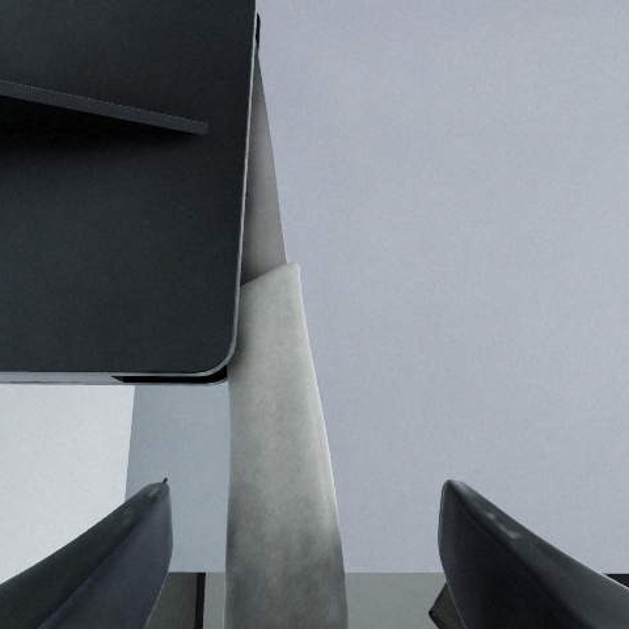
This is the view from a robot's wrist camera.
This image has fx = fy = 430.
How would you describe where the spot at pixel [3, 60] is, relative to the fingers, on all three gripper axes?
Left: 10.2cm, up: 13.1cm and forward: 5.7cm
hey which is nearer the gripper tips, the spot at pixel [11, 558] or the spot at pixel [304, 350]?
The spot at pixel [304, 350]
